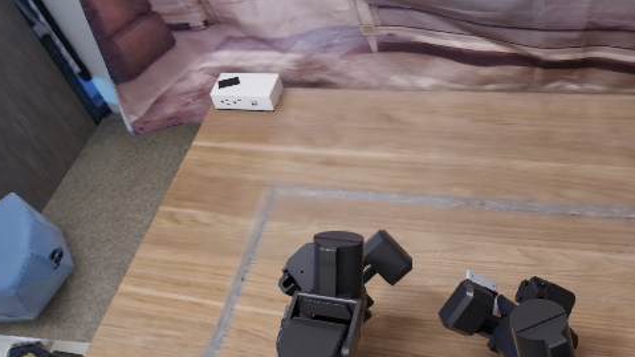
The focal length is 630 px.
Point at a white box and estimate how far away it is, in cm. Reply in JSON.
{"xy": [224, 96], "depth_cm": 133.2}
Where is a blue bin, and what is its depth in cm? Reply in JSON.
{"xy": [16, 247], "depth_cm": 181.8}
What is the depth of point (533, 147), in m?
1.111
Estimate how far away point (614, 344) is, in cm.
86.0
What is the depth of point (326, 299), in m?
0.670
